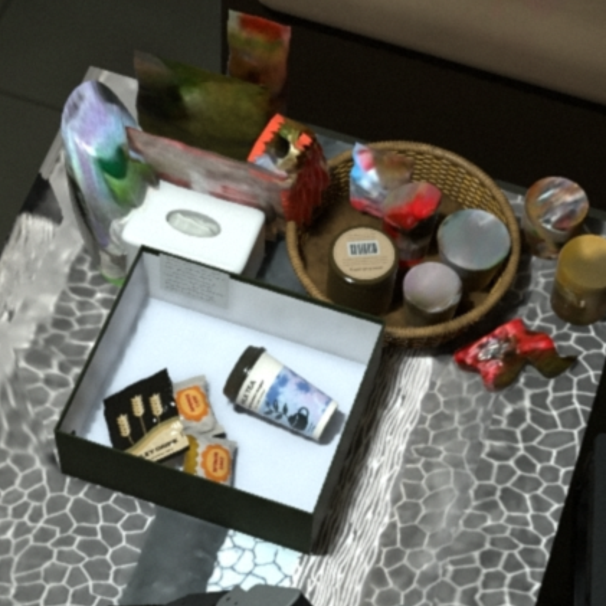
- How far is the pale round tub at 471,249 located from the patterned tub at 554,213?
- 0.4 feet
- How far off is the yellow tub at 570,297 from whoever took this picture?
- 7.3 feet
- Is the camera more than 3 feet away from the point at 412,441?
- yes
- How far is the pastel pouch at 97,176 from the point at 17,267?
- 0.6 feet
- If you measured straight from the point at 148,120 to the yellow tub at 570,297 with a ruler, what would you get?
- 2.0 feet
